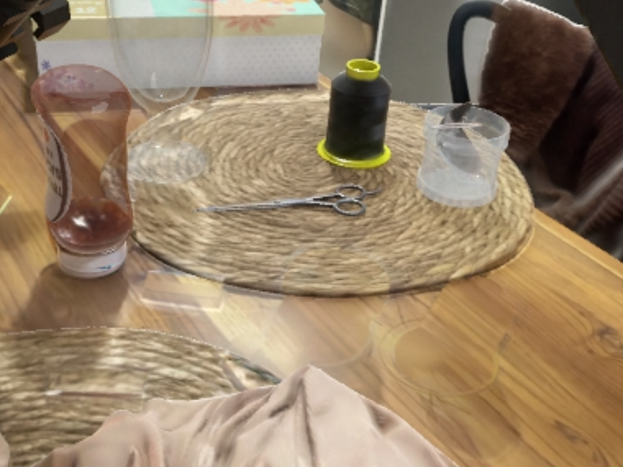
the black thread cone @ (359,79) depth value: 73 cm
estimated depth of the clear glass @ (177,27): 64 cm
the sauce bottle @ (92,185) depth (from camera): 55 cm
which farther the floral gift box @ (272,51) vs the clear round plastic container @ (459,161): The floral gift box
